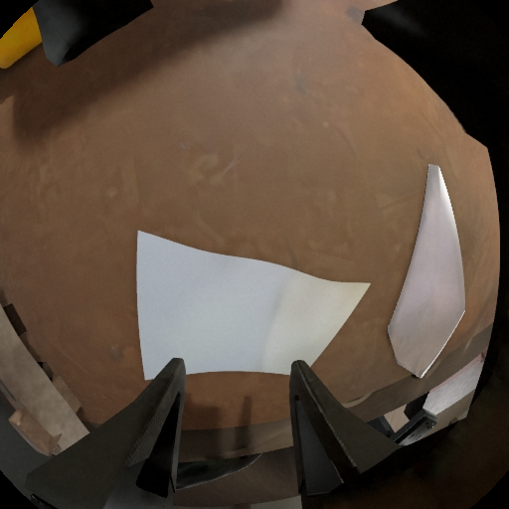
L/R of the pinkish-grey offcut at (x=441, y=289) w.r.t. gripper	Right.
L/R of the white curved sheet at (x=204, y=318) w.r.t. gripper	Left.
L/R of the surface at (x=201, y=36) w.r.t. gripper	Left.
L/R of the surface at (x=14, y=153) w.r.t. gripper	Left.
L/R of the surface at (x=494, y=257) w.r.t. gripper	Right.
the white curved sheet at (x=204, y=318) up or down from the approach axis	Down.
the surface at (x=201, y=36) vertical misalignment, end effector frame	20.0 cm up.
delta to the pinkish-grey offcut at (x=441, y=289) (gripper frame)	21.6 cm right, 3.0 cm down and 8.3 cm forward.
